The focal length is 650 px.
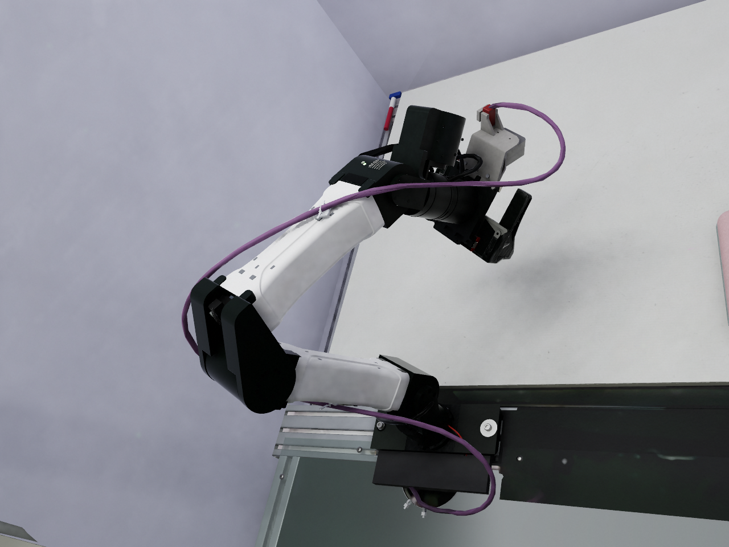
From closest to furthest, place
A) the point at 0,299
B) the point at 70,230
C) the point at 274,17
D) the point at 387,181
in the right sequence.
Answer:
the point at 387,181, the point at 0,299, the point at 70,230, the point at 274,17

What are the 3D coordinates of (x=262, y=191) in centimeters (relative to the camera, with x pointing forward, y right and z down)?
(114.0, -17.9, -14.3)

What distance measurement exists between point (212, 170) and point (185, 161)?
55 millimetres

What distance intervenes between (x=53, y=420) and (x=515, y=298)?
0.664 m

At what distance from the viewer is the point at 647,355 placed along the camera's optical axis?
0.848m

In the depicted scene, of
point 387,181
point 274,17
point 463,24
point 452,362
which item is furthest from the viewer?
point 463,24

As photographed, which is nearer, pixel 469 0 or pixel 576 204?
pixel 576 204

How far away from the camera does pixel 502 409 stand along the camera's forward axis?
36.25 inches

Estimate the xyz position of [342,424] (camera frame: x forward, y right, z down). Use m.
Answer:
(1.059, -0.037, 0.245)

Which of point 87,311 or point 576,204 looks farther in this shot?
point 576,204

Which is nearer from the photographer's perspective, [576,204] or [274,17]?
[576,204]

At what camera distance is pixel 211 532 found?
0.982m

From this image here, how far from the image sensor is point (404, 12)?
1.303 m

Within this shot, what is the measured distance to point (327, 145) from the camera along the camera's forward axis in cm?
130.9

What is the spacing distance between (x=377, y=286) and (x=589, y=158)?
419 millimetres

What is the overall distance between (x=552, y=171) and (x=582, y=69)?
1.855 ft

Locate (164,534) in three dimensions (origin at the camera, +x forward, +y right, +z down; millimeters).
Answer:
(913, -281, 366)

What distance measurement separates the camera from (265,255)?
0.669m

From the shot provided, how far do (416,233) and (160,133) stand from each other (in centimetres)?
47.7

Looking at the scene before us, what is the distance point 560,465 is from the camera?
0.833 meters

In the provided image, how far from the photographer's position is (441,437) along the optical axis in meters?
0.909

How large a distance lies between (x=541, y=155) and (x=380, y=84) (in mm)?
502

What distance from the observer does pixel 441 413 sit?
2.974 ft
